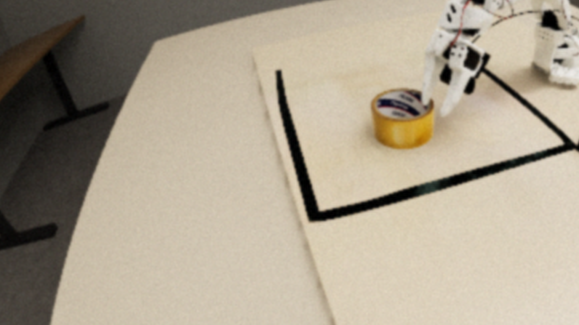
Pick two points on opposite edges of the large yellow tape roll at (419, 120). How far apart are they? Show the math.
Physical size ≈ 8.6 cm
Edges: (371, 118), (433, 118)
Apparent size = 433 - 371 = 62 px
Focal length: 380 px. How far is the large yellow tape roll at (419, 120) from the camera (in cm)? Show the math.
Distance = focal length × physical size / apparent size = 380 × 8.6 / 62 = 52.7 cm
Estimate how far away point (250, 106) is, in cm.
69.2
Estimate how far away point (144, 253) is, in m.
0.431
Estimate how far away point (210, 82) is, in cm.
80.0
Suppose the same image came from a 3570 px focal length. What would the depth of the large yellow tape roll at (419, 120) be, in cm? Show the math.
Distance = focal length × physical size / apparent size = 3570 × 8.6 / 62 = 495.2 cm
